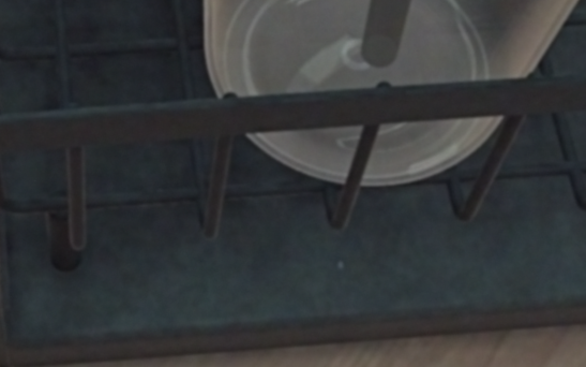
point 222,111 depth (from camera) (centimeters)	22.9
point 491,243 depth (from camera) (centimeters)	31.9
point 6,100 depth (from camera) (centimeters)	30.8
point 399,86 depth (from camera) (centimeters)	23.3
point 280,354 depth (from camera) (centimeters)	31.8
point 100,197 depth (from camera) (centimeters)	27.9
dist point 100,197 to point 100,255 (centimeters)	2.8
